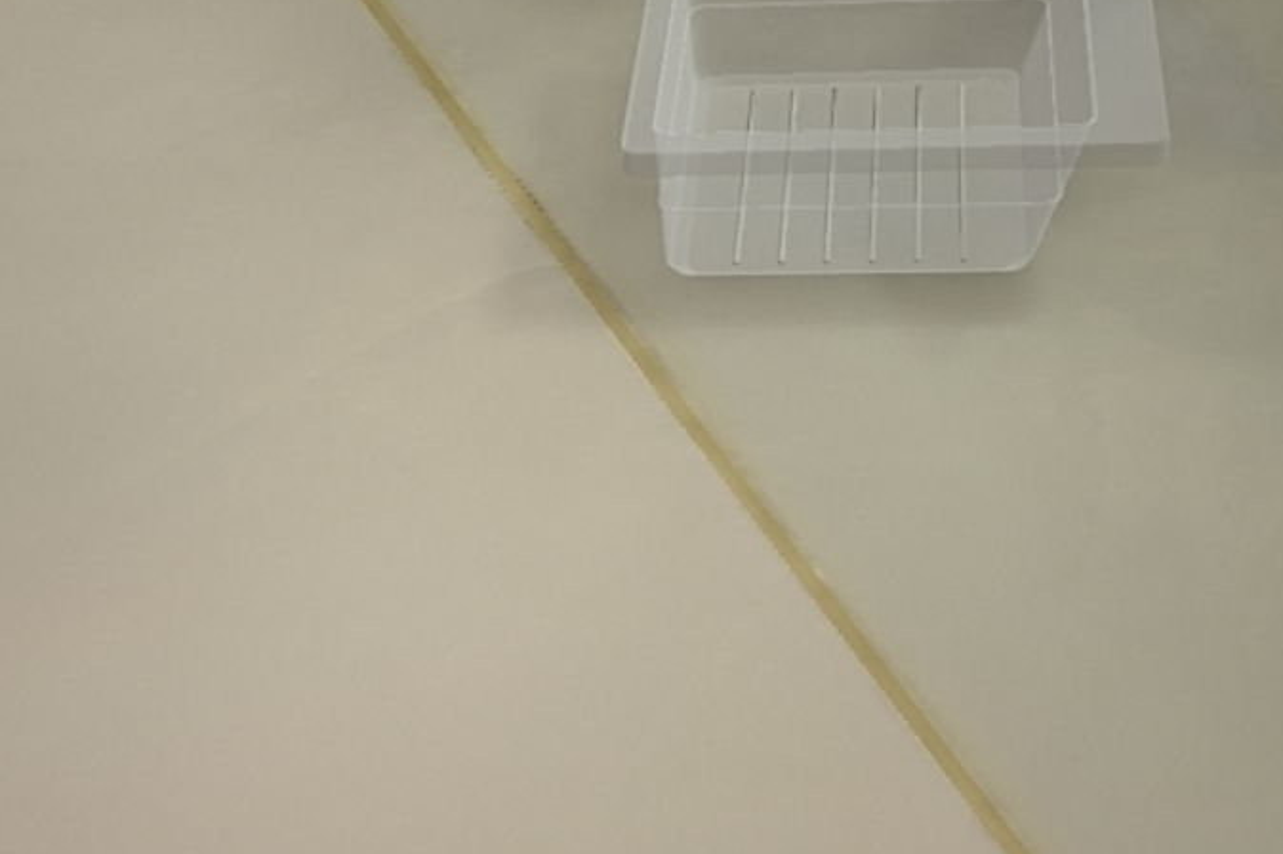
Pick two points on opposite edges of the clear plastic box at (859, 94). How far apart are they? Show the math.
Real size ~ 11.6 cm
Edge pixels: (627, 103), (1162, 83)
Apparent size = sqrt((1162 - 627)**2 + (103 - 83)**2) = 535 px
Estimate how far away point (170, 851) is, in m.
0.406
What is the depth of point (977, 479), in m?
0.456
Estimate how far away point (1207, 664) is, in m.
0.414
